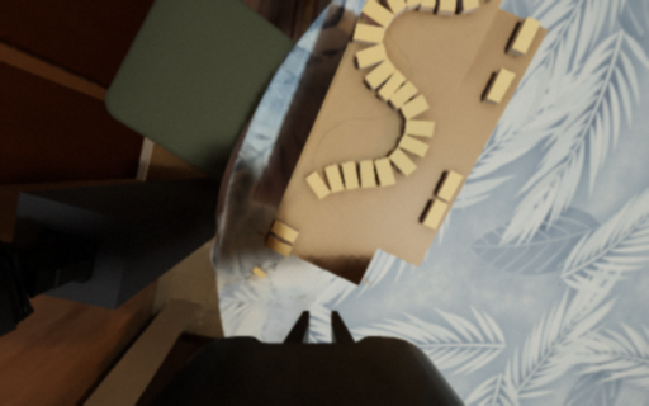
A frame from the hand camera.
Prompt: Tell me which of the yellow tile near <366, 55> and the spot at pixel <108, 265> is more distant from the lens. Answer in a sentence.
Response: The spot at pixel <108, 265> is the more distant one.

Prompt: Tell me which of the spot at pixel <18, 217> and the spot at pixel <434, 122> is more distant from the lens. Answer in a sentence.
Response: The spot at pixel <18, 217> is the more distant one.

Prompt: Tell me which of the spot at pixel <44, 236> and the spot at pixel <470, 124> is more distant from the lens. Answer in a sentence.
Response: The spot at pixel <44, 236> is the more distant one.

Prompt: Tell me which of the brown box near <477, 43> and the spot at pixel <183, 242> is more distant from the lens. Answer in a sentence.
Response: The spot at pixel <183, 242> is the more distant one.

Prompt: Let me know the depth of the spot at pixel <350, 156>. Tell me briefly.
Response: Maybe 150 mm.

